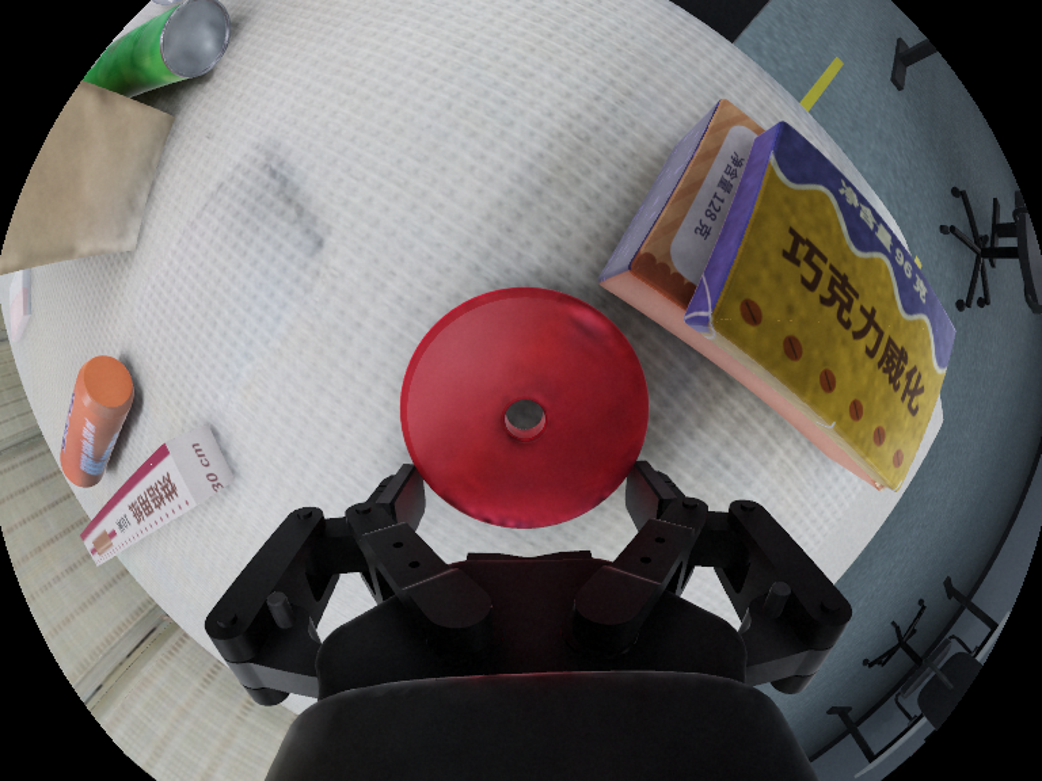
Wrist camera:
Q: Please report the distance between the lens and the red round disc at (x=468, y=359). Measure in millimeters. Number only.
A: 128
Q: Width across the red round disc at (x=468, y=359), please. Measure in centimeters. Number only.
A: 9.2
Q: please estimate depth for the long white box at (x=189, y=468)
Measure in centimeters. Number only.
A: 15.2
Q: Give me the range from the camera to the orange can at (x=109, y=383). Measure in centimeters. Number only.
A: 14.7
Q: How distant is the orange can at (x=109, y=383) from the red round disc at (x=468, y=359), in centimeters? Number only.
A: 27.8
